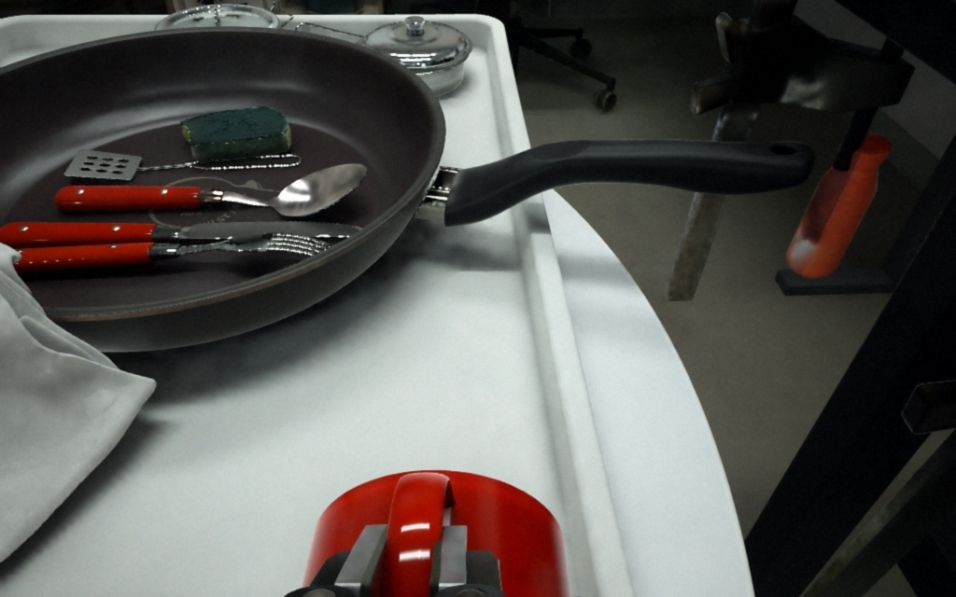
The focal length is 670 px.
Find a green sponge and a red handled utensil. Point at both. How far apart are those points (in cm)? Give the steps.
Green sponge: pixel (249, 135), depth ≈ 45.0 cm
Red handled utensil: pixel (343, 182), depth ≈ 41.3 cm
Difference in the image plane ≈ 8.0 cm
Depth difference = 45.0 − 41.3 = 3.7 cm
Total distance = √(difference in the image plane² + depth difference²) = √(8.0² + 3.7²) = 8.8 cm
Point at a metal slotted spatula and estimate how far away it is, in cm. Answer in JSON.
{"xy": [131, 167], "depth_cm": 44.3}
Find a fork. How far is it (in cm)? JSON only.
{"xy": [105, 259], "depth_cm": 35.8}
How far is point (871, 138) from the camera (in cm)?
36.4
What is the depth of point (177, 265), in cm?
37.5
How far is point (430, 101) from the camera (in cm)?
41.7
